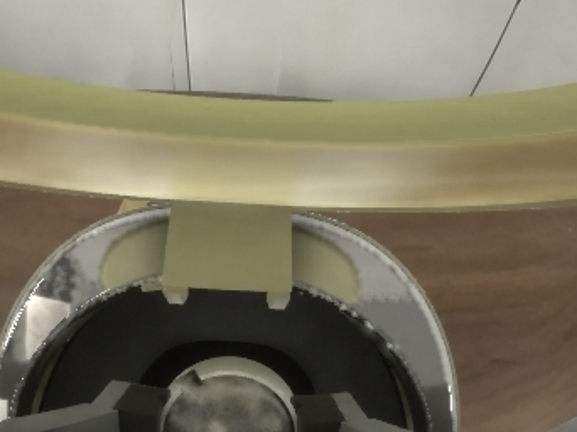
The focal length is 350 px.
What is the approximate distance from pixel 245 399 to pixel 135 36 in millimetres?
436

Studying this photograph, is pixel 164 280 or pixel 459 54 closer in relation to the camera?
pixel 164 280

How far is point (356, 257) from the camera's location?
0.083 meters

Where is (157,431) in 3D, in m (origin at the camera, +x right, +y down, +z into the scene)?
(-0.025, 0.046, 0.060)

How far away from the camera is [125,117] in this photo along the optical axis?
2.0cm

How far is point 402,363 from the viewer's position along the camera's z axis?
7.7cm

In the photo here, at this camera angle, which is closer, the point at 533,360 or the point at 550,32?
the point at 533,360

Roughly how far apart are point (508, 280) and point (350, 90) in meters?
0.309

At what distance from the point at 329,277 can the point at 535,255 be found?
1.066 feet

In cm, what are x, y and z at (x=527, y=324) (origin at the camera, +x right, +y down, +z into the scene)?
(21.7, 10.0, 25.5)

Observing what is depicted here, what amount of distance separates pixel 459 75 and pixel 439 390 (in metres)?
0.447

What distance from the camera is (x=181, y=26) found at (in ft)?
1.193

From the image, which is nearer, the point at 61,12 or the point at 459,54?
the point at 61,12

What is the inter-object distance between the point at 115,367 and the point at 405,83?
45.0cm

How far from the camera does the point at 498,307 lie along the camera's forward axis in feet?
0.852

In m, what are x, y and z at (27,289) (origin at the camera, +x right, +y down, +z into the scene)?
(-0.063, 0.020, 0.067)

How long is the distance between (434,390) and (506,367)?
0.232 m

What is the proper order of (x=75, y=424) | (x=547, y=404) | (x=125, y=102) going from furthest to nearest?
1. (x=547, y=404)
2. (x=75, y=424)
3. (x=125, y=102)

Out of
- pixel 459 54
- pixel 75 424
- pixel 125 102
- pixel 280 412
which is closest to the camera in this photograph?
pixel 125 102

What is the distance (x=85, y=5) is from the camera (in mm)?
312

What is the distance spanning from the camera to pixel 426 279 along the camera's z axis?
265mm

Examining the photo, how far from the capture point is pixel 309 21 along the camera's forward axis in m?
0.360

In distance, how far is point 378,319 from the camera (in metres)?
0.078
